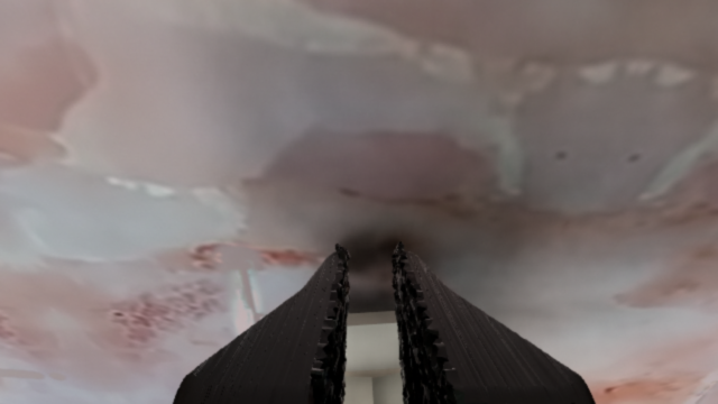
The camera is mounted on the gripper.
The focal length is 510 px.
Q: what depth is the spot at pixel 518,396 at
A. 1.5 cm
B. 4.2 cm
C. 7.2 cm
D. 2.5 cm
A: C.
Q: The spot at pixel 261,358 is how far from the camera?
A. 8.1 cm
B. 18.4 cm
C. 12.2 cm
D. 5.4 cm
A: A.
Q: Distance, the spot at pixel 515,340 to the spot at pixel 518,396?
A. 6.4 cm
B. 1.7 cm
C. 3.3 cm
A: B.
